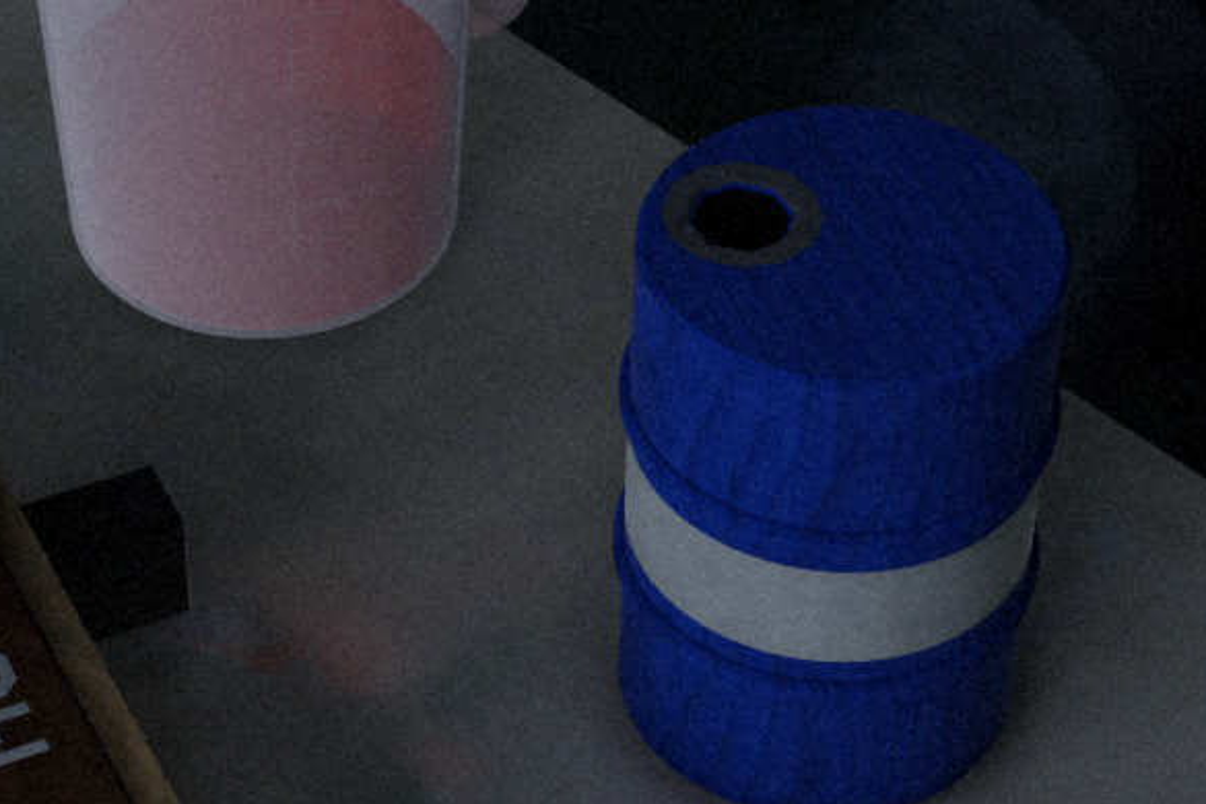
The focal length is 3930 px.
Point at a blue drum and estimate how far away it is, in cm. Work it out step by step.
Pixel: (897, 549)
Edges: (627, 448), (1041, 477)
Apparent size = √((1041 − 627)² + (477 − 448)²) = 415 px
Physical size ≈ 5.8 cm
Distance from the camera = focal length × physical size / apparent size = 3930 × 5.8 / 415 = 54.9 cm
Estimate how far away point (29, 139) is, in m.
0.691
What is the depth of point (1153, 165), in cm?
82.3
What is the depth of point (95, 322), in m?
0.657
